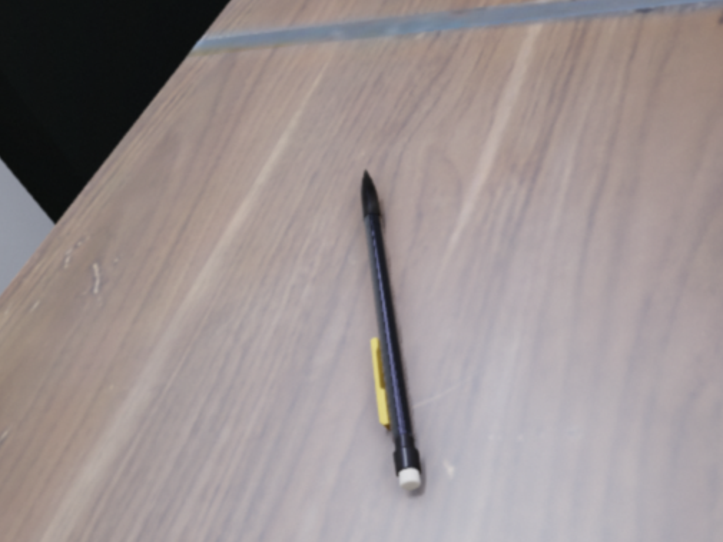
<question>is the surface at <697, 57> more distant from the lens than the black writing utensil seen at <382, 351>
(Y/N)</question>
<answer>Y</answer>
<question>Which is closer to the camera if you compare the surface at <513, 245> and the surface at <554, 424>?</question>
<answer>The surface at <554, 424></answer>
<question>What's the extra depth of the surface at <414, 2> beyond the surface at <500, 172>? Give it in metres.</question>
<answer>Approximately 0.116 metres</answer>
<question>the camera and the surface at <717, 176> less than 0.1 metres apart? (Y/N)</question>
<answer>N</answer>
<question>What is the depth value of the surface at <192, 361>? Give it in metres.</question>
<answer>Approximately 0.285 metres</answer>
